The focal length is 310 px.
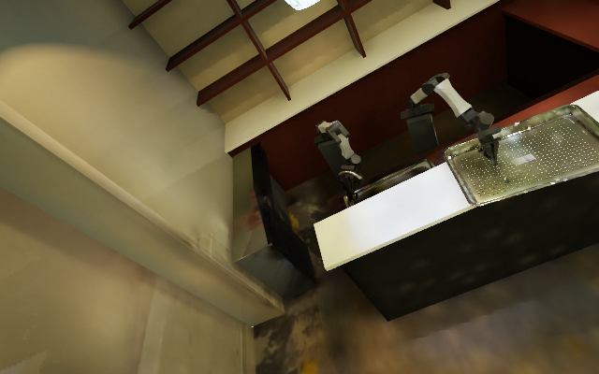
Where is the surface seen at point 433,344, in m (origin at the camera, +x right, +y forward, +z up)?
(0.868, 2.023, -1.019)

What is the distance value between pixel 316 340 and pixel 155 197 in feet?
5.195

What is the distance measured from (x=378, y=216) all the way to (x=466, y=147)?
56.9 centimetres

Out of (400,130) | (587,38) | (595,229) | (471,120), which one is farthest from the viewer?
(400,130)

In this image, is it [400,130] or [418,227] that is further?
[400,130]

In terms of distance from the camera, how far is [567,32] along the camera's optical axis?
2089 millimetres

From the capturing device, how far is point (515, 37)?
8.670ft

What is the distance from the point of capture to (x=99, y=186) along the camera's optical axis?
1.499 metres

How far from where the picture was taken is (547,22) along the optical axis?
2.230 metres

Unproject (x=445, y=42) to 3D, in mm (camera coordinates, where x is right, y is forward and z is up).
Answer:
(1290, 2757, 1273)

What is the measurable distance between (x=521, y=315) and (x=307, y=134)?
7.296 ft

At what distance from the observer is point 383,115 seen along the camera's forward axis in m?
3.162

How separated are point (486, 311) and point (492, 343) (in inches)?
7.39

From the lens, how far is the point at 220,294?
2310mm

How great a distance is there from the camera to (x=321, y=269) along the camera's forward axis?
276.8 centimetres

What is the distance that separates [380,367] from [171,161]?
6.516ft

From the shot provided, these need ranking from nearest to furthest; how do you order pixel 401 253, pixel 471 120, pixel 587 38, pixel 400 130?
pixel 471 120 < pixel 401 253 < pixel 587 38 < pixel 400 130

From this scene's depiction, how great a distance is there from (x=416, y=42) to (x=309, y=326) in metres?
2.548

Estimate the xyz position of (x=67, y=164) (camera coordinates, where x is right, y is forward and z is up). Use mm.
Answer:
(-1030, 1392, 102)

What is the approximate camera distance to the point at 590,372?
63.89 inches

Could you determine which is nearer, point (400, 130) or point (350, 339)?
point (350, 339)

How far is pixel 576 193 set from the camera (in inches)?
61.05

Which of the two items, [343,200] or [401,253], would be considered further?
[343,200]
